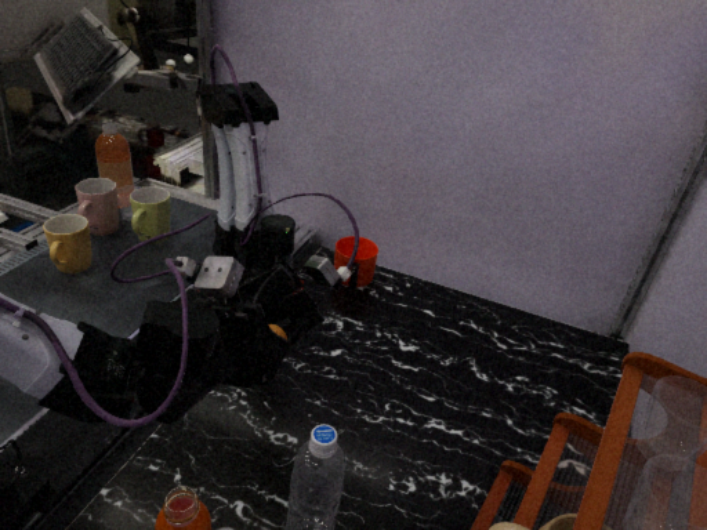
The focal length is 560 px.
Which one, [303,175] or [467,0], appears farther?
[303,175]

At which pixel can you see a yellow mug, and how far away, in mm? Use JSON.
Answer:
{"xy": [78, 243], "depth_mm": 1111}

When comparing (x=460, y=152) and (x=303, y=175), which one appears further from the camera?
(x=303, y=175)

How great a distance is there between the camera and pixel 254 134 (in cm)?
89.9

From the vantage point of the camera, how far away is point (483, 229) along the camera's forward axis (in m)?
1.247

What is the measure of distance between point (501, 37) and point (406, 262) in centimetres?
55.1

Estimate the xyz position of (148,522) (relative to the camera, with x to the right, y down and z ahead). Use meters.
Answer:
(-0.271, 0.340, 0.738)

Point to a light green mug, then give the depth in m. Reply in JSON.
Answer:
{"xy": [151, 216], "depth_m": 1.219}

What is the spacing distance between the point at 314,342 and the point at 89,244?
0.509m

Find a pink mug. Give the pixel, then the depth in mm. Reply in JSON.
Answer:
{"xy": [102, 196], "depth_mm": 1217}

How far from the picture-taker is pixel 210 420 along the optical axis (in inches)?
34.89

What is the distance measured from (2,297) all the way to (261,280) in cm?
35.2

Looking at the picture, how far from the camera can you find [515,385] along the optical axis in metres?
1.028

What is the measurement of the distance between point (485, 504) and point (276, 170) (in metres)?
0.903

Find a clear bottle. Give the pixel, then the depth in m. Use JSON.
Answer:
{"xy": [318, 500], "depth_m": 0.646}

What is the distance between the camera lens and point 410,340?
43.35 inches

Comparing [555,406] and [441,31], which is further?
[441,31]

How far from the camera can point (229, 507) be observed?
2.520 ft

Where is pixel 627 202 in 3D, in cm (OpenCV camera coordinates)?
(54.0, -12.4, 110.1)

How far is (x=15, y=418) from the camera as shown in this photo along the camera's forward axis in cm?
84.5

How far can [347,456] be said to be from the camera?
859mm
